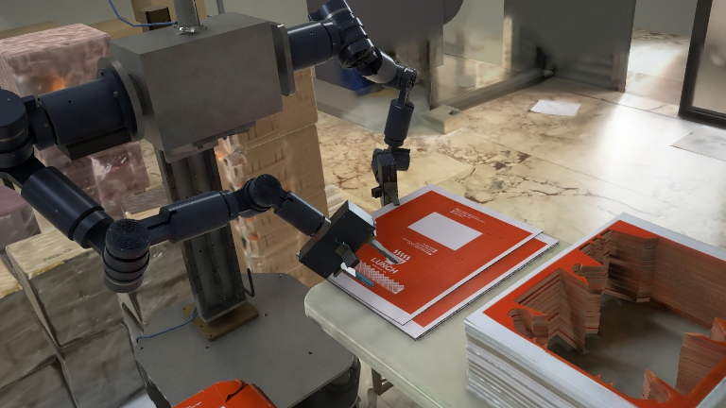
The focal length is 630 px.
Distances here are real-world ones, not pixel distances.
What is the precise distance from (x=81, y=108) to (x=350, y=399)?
41.23 inches

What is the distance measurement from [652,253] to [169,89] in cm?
101.2

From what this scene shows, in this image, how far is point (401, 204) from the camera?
67.35 inches

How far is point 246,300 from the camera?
1.864m

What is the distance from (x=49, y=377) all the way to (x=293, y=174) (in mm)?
1001

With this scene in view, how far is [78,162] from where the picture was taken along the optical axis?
2379 mm

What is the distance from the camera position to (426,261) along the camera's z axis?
4.835 feet

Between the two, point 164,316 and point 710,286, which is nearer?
point 710,286

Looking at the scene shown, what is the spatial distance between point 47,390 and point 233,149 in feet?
3.124

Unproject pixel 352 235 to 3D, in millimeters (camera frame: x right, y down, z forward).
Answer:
(-22, 64, 1275)

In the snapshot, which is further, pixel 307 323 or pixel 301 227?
pixel 307 323

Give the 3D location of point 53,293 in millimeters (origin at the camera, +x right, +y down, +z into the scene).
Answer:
(-934, 270, 1895)

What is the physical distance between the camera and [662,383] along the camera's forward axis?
909 mm

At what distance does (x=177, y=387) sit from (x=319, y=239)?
0.684m

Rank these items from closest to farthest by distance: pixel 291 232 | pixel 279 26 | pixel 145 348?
pixel 279 26, pixel 145 348, pixel 291 232

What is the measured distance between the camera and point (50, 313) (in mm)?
1908

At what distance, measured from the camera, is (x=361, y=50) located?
1.520 meters

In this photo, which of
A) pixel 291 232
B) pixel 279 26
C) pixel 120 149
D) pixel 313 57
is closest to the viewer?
pixel 279 26

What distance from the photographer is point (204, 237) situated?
1744 millimetres

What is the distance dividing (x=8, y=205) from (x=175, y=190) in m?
0.893

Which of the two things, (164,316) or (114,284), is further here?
(164,316)

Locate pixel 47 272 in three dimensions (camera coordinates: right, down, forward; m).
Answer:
(-0.935, 0.203, 1.862)

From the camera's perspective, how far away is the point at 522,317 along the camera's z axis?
3.574 ft
